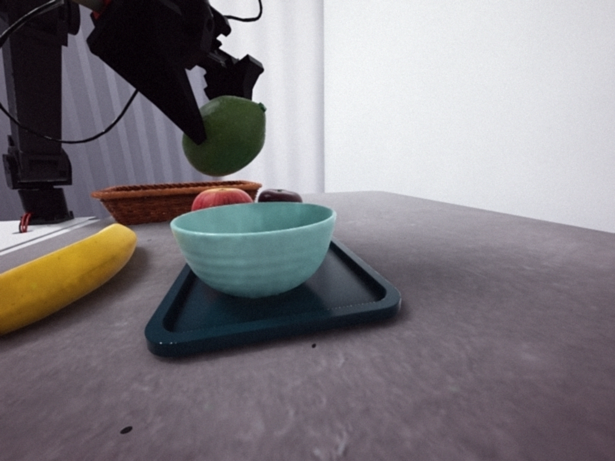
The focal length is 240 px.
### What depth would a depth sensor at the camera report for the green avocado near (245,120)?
18.4 centimeters

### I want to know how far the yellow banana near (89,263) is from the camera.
18.5 centimeters

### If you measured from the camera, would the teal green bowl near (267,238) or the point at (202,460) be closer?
the point at (202,460)

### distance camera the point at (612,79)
33.4 centimeters

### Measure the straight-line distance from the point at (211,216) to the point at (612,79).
55.3 centimeters

